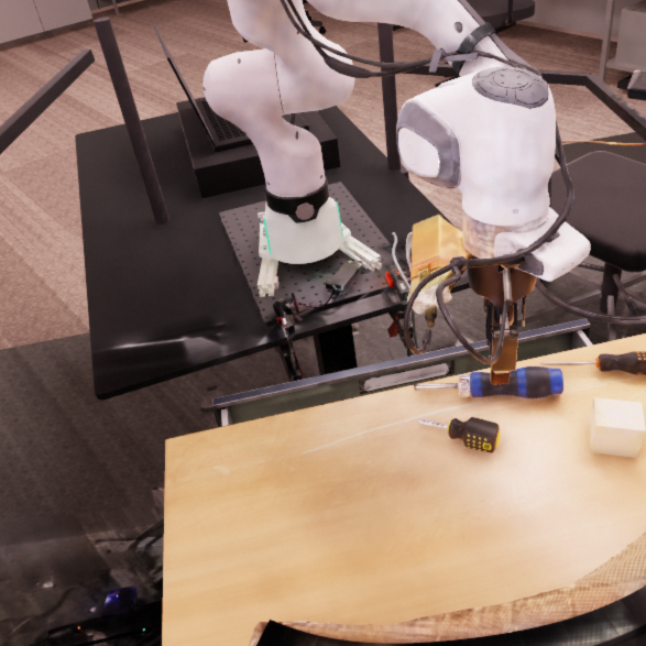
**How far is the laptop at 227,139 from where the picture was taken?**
1.70m

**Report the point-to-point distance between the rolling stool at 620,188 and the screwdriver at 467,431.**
1.39m

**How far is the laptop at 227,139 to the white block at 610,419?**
1.24m

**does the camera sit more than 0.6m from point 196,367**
yes

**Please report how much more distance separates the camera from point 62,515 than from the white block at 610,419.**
1.18m

